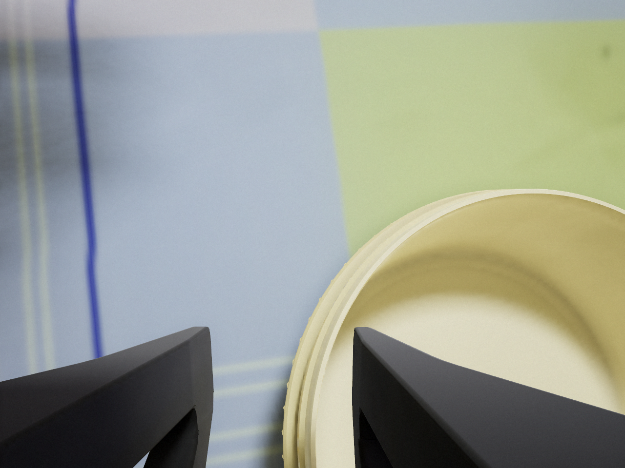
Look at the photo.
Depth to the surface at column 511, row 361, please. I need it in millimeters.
It's roughly 201 mm from the lens.
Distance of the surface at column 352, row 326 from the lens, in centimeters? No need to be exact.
Maybe 19 cm.
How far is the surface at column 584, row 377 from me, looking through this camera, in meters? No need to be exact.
0.21 m, roughly.
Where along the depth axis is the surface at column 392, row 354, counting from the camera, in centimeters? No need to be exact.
8 cm or so.
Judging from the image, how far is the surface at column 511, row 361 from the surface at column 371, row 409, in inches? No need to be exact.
Approximately 5 in.
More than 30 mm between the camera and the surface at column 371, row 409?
yep
